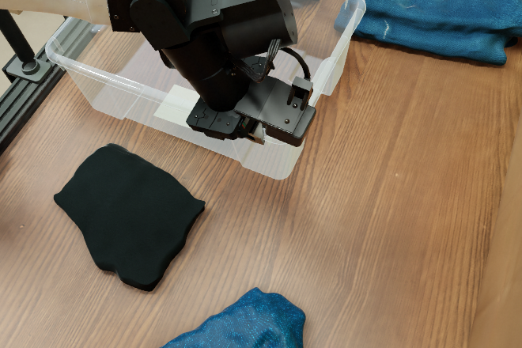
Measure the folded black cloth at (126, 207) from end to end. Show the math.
Actual span ≈ 16.0 cm
Endpoints: (92, 258), (156, 166)
Span in the image = sqrt((156 - 92)^2 + (258 - 166)^2) = 112 px
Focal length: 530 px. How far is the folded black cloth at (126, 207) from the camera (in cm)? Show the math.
Depth = focal length * actual span / span in the image = 530 * 16.0 / 112 = 75.7 cm
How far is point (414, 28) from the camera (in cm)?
87.5
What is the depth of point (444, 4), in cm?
87.5
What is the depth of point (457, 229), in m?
0.722
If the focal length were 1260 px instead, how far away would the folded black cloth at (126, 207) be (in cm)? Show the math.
Depth = focal length * actual span / span in the image = 1260 * 16.0 / 112 = 180.0 cm
